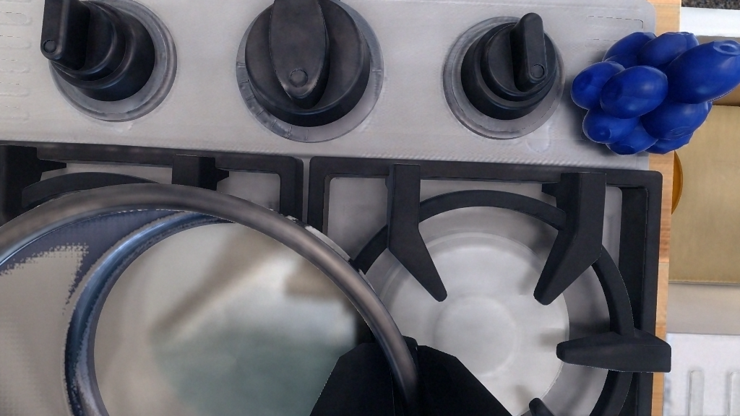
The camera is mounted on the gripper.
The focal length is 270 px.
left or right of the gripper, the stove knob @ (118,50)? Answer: Left, as far as I can tell.
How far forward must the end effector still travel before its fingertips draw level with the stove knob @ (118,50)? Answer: Roughly 1.6 in ahead of the tips.
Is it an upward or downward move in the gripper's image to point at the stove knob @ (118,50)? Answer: Up, as the camera sees it.
